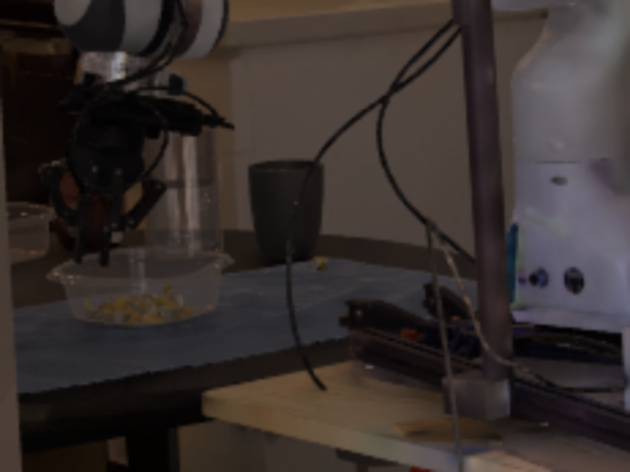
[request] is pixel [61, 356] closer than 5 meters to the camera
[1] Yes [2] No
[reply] 1
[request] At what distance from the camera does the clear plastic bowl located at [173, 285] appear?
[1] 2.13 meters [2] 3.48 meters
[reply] 2
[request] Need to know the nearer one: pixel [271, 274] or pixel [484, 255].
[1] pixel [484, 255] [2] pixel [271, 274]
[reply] 1
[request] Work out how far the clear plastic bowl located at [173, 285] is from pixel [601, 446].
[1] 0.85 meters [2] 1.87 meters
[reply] 1
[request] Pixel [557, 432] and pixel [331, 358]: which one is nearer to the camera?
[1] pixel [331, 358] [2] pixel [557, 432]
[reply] 2
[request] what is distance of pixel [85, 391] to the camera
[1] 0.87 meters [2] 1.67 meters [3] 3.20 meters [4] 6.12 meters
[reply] 3
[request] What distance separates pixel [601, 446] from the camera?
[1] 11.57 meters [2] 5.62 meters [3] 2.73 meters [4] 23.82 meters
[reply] 3
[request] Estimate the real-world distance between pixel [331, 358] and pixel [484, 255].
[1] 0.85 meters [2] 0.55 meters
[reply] 2
